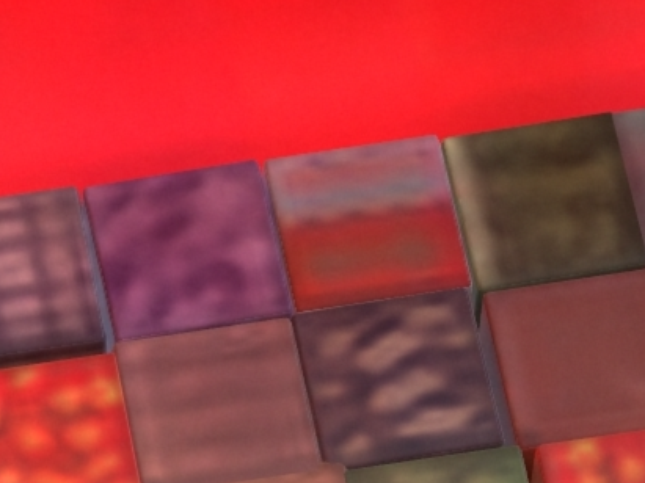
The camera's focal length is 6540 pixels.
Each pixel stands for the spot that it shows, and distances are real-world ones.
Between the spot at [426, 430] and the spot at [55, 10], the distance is 6.2 cm.
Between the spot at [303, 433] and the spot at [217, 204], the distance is 3.0 cm.
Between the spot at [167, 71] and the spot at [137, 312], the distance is 2.7 cm.
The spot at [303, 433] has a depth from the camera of 71.7 cm.
